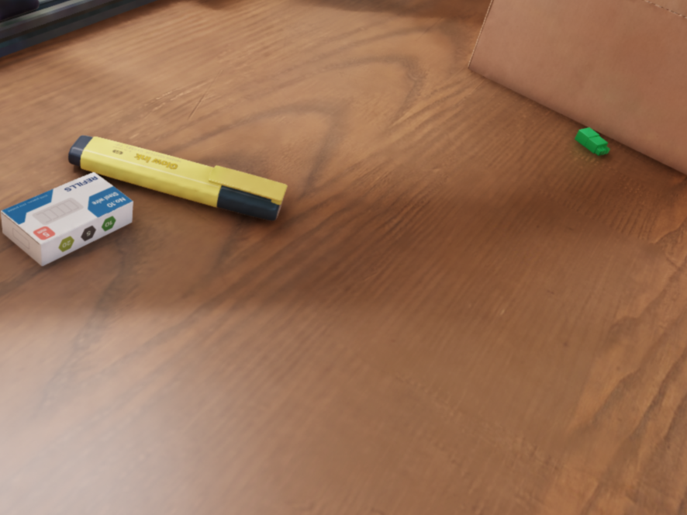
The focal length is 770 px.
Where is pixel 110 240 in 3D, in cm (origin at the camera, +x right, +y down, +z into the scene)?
(-11.4, -0.8, 37.5)

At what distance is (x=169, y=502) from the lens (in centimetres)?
27.9

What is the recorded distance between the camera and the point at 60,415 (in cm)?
29.6

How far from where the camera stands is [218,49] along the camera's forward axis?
0.545 m

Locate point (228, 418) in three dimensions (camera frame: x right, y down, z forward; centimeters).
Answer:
(-4.7, 6.6, 31.2)

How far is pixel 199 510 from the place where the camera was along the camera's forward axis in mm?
279

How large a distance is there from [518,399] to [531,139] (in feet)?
0.821

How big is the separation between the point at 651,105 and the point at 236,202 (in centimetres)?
32.3

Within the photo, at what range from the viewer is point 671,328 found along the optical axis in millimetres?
422

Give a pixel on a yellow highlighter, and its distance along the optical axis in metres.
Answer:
[185, 184], 0.402 metres

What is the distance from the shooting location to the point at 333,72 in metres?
0.558

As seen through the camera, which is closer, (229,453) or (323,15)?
(229,453)

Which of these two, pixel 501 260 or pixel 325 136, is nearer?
pixel 501 260

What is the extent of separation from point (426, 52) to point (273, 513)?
434mm

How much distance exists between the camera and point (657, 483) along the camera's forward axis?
0.338 m

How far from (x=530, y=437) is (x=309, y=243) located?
15.0 cm

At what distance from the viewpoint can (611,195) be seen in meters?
0.515

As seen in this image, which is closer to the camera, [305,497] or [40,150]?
[305,497]
